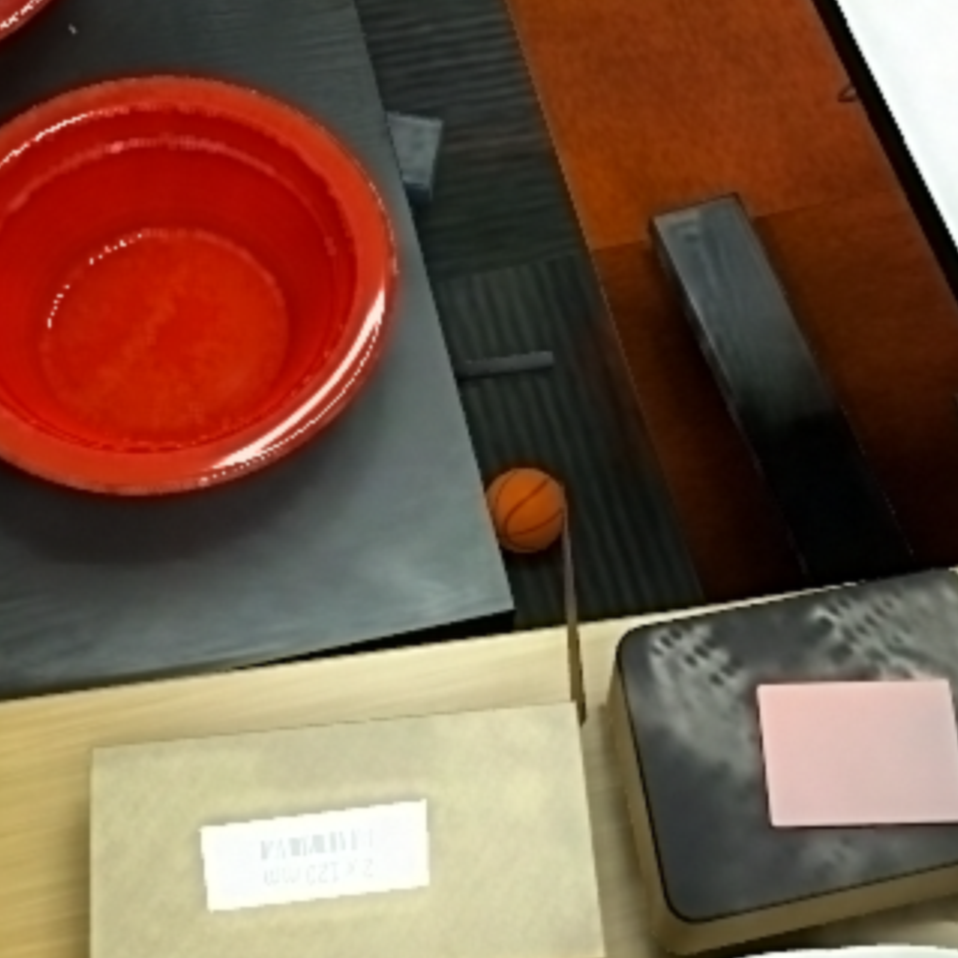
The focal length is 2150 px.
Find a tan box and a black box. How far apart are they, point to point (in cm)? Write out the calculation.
Tan box: pixel (379, 842), depth ~ 66.9 cm
Black box: pixel (899, 767), depth ~ 68.7 cm
Offset in the image plane ~ 16.6 cm
Depth offset = 68.7 - 66.9 = 1.8 cm
Straight-line distance = sqrt(offset in the image plane**2 + depth offset**2) = sqrt(16.6**2 + 1.8**2) = 16.7 cm
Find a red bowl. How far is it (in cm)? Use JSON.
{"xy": [169, 316], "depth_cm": 83.2}
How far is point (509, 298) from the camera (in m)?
1.70
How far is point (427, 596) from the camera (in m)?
0.79
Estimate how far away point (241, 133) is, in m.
0.82
